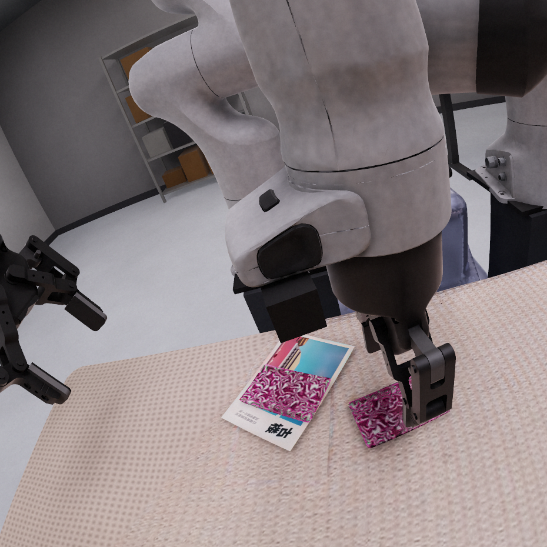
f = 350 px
<question>camera to the magenta patterned card deck at pixel (x=282, y=396) longer than camera to the spot at (x=418, y=194)? Answer in JSON.</question>
<answer>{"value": true}</answer>
<question>distance from camera to the spot at (x=292, y=151) in cm? Answer in JSON.</question>
<answer>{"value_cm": 15.9}</answer>
<question>How far away does the spot at (x=375, y=436) sit from the point where this was shot in cm? Answer in JSON.</question>
<answer>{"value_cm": 29.1}</answer>
<question>Say the depth of the spot at (x=384, y=517). In cm, please. Answer in JSON.</question>
<answer>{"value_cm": 22.9}</answer>
<question>Farther one, the spot at (x=6, y=544) or the spot at (x=397, y=236)? Answer in JSON.</question>
<answer>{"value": "spot at (x=6, y=544)"}</answer>
<question>The spot at (x=253, y=432) is how far from the camera in cm? Answer in JSON.</question>
<answer>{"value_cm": 33.5}</answer>
<question>How long would a straight line from the magenta patterned card deck at pixel (x=282, y=396) to the spot at (x=384, y=517) be in cm? Answer in JSON.</question>
<answer>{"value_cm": 17.0}</answer>
<question>How far does the spot at (x=418, y=194) sit from the spot at (x=375, y=436) in cm? Answer in JSON.</question>
<answer>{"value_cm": 23.4}</answer>
